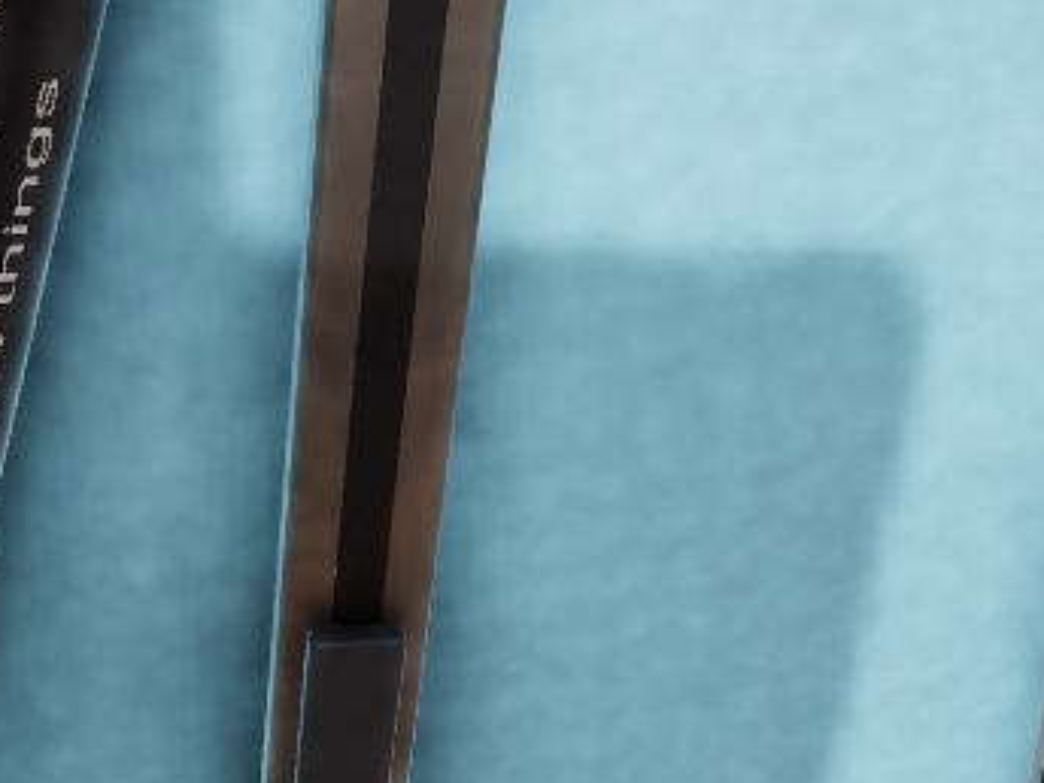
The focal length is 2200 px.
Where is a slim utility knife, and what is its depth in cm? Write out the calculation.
Pixel: (335, 660)
Opposite edges: (285, 458), (448, 473)
Size in pixels = sqrt((448 - 285)**2 + (473 - 458)**2) = 164 px
True size ~ 1.1 cm
Distance from the camera = focal length * true size / size in pixels = 2200 * 1.1 / 164 = 14.8 cm
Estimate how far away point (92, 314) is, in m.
0.15
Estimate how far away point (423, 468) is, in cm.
15.0
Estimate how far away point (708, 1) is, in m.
0.14
